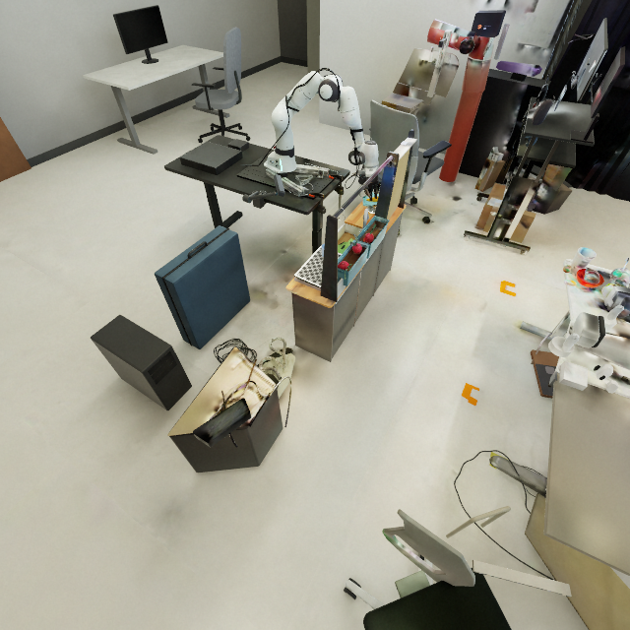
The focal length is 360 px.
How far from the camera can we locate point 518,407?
2.138 metres

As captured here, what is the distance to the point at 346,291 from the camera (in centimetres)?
205.9

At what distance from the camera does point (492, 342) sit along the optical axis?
8.057 ft

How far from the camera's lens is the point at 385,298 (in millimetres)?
2723

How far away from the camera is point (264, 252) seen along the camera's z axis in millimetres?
3082

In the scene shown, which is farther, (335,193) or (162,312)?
(335,193)

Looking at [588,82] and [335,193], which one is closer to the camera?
[588,82]

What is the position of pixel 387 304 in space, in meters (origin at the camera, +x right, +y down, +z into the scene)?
(0.537, -0.077, 2.683)

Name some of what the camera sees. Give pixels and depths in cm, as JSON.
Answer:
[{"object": "work chair", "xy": [450, 562], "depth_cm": 108.3}, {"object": "flight case", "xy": [215, 281], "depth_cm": 223.5}]

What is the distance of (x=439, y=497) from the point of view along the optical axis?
1.809 m

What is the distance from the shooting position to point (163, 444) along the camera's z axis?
1.986 metres

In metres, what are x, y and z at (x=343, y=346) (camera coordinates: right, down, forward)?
(0.189, 0.208, 2.430)

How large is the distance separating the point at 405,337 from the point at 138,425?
174.4cm

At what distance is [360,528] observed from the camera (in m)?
1.721

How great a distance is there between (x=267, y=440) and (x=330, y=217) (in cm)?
115.3

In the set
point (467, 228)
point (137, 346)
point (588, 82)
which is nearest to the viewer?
point (137, 346)

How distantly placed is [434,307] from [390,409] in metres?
0.922

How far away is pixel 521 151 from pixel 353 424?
2.298m
